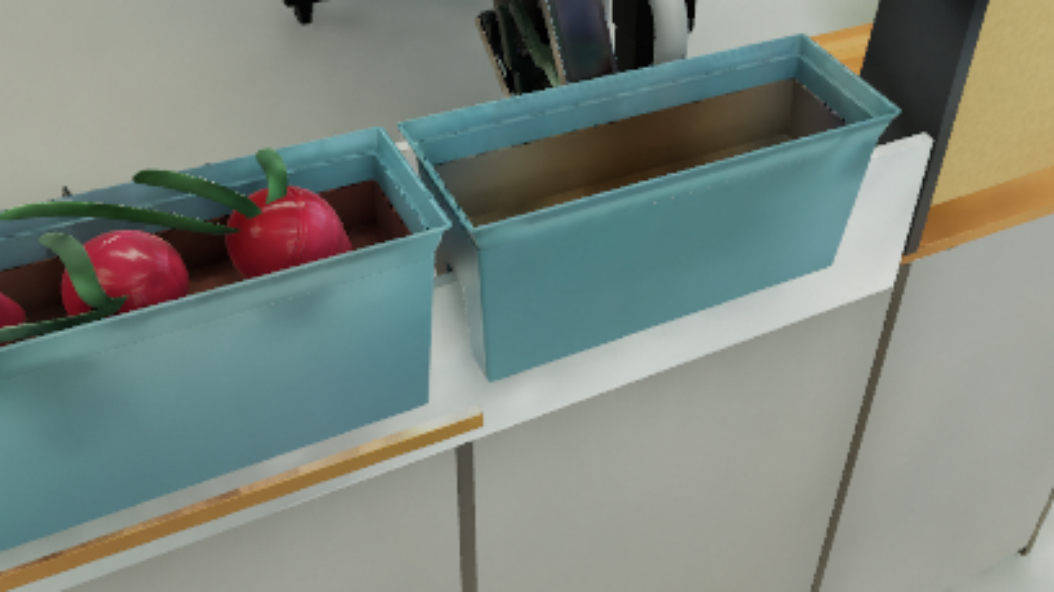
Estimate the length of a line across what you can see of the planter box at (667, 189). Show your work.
Actual span ≈ 14.5 cm
Endpoints: (637, 70), (698, 312)
Span in pixels = √((698 − 637)² + (312 − 70)²) = 250 px
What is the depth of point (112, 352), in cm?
46.8
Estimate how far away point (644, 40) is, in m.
1.44
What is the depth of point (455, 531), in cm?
72.0
